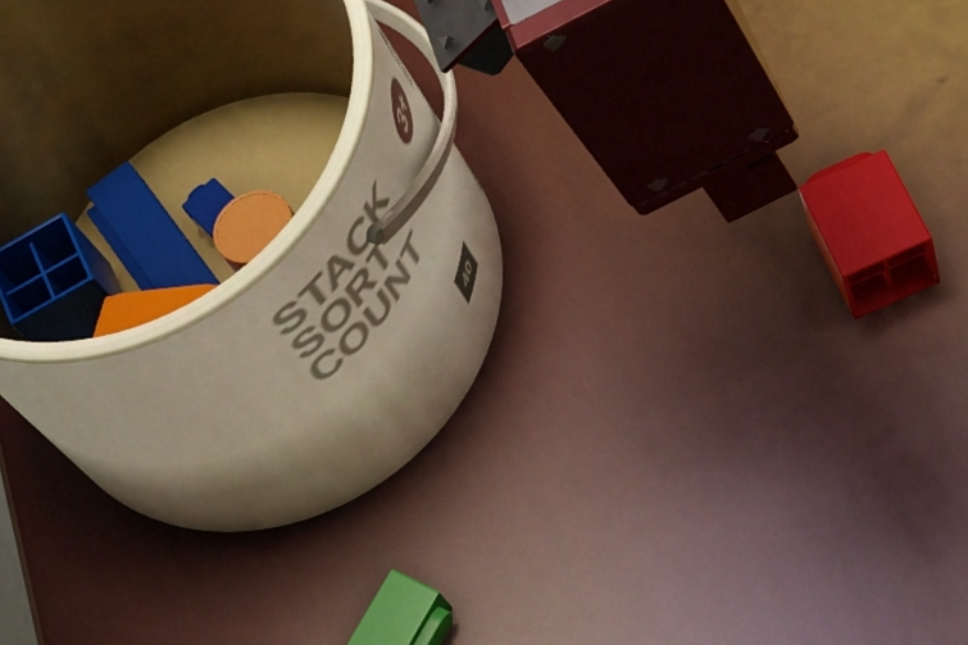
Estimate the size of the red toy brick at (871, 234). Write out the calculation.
Real span ~ 5.0 cm
Edge pixels: (836, 163), (902, 298)
Span in pixels = sqrt((902 - 836)**2 + (298 - 163)**2) = 150 px
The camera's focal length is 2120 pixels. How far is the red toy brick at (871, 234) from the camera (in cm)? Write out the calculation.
Depth = focal length * real span / span in pixels = 2120 * 5.0 / 150 = 70.7 cm
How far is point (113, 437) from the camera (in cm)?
65.4
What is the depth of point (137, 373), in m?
0.61
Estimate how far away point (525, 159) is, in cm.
76.7
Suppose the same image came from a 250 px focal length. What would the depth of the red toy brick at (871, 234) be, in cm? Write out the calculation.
Depth = focal length * real span / span in pixels = 250 * 5.0 / 150 = 8.3 cm
